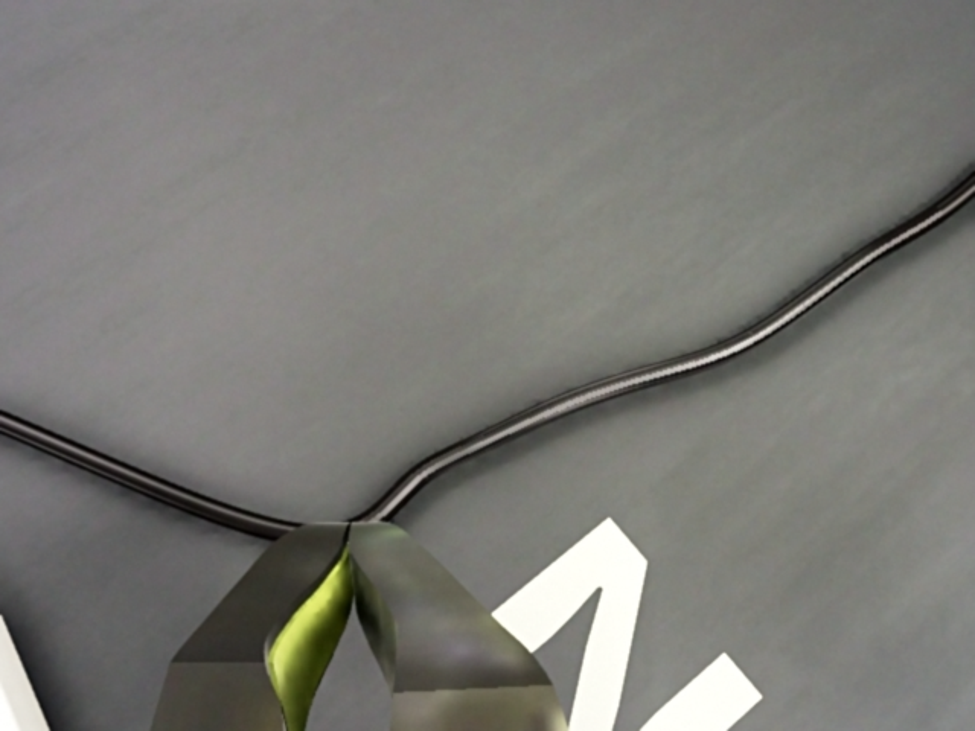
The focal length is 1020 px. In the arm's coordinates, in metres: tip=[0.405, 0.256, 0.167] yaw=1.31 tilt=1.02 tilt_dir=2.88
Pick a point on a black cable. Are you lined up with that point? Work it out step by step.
Black cable: at (884, 247)
Going straight down, the gripper lands at: (478, 613)
Offset right in the picture ≈ 0.083 m
Offset up in the picture ≈ 0.074 m
Picture right, in the arm's axes = (cos(yaw), sin(yaw)) = (cos(1.31), sin(1.31)) = (0.258, 0.966)
Picture up, in the arm's axes = (-sin(yaw), cos(yaw)) = (-0.966, 0.258)
Move = offset right × picture right + offset up × picture up = 0.083 × (0.258, 0.966) + 0.074 × (-0.966, 0.258) = (-0.050, 0.099) m
Target = tip + move = (0.405, 0.256) + (-0.050, 0.099) = (0.355, 0.355) m
Length of the move = √((-0.050)² + 0.099²) = 0.111 m
Lined up (within 0.02 m)? 0.111 ≥ 0.02, so no
